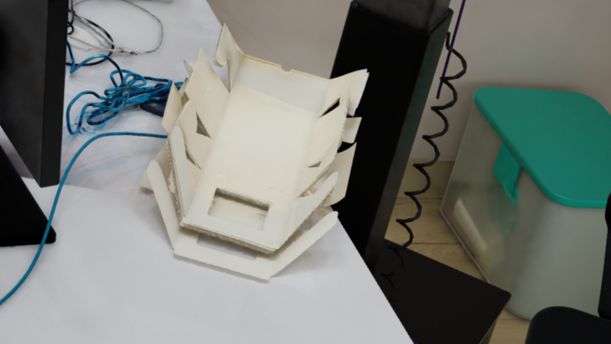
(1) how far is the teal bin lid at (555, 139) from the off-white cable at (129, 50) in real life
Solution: ~159 cm
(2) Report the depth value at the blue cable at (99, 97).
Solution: ~257 cm
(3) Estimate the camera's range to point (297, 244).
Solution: ~239 cm
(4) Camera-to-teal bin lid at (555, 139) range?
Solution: ~412 cm
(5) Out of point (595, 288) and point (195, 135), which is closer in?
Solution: Point (195, 135)
